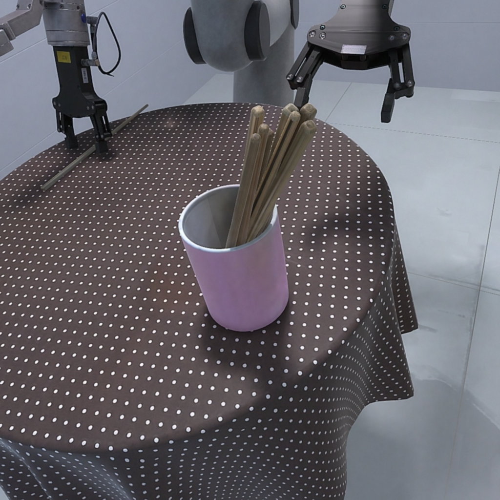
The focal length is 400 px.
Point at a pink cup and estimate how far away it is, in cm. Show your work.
Location: (254, 302)
Opposite edges: (217, 187), (263, 327)
Size in pixels = √((263 - 217)² + (327 - 187)²) = 147 px
Actual size ≈ 13.6 cm
Depth = focal length × actual size / size in pixels = 400 × 13.6 / 147 = 37.0 cm
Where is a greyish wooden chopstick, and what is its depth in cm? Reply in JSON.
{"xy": [90, 151], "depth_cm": 65.6}
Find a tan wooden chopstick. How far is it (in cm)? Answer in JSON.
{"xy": [278, 157], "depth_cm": 20.6}
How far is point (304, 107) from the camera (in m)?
0.182
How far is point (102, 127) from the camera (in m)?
0.607
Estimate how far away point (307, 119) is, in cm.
18.3
